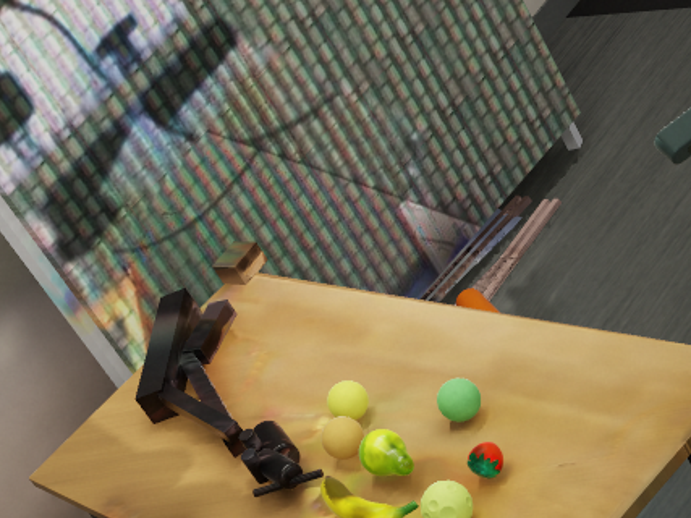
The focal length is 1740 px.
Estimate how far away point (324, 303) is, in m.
2.808
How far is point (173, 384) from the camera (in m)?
2.808
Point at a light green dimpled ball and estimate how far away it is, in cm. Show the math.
Pixel: (442, 515)
Endpoints: (421, 506), (472, 506)
Span in pixels = 472 − 421 = 51 px
Actual span ≈ 6.4 cm
Depth = focal length × actual span / span in pixels = 1740 × 6.4 / 51 = 218.4 cm
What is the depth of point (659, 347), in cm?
227.6
